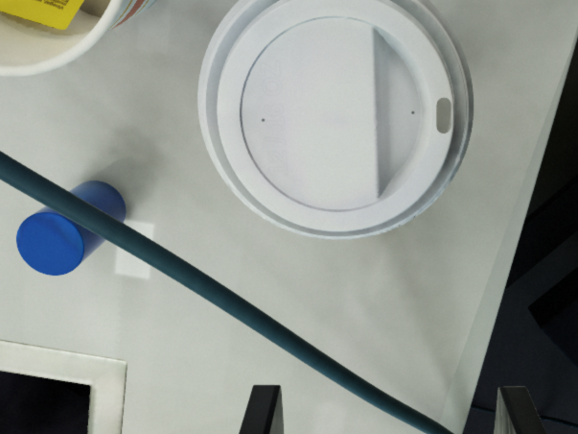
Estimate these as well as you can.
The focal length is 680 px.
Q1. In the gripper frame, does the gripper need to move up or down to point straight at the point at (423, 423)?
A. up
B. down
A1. B.

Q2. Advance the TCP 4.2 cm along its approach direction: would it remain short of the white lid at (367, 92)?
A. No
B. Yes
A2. B.

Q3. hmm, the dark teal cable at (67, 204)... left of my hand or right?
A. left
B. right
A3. A.

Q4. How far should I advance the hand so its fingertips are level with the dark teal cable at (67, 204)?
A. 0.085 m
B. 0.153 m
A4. A.

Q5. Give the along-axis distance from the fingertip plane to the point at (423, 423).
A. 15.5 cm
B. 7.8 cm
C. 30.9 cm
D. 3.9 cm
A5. A.

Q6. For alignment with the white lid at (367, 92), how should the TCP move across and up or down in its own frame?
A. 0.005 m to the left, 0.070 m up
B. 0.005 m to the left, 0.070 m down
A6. A.

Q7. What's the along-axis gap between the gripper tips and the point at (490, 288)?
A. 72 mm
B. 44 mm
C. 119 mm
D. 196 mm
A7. D.

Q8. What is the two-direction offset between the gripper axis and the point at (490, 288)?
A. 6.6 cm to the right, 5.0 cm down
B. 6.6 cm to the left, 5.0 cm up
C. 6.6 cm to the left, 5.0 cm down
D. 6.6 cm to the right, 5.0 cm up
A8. A.

